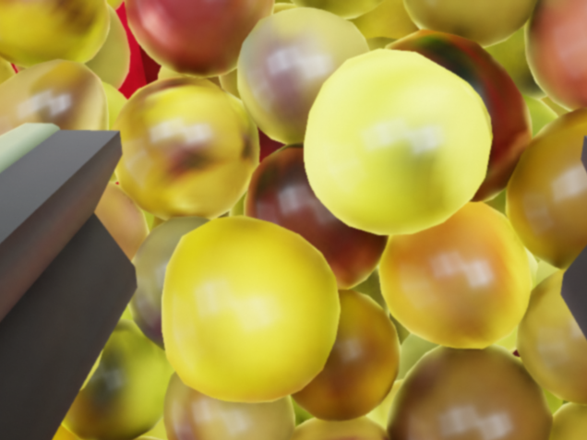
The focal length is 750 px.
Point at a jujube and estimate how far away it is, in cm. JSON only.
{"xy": [396, 168], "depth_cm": 12.7}
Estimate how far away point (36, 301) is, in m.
0.08
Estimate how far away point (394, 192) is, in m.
0.13
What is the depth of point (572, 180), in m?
0.15
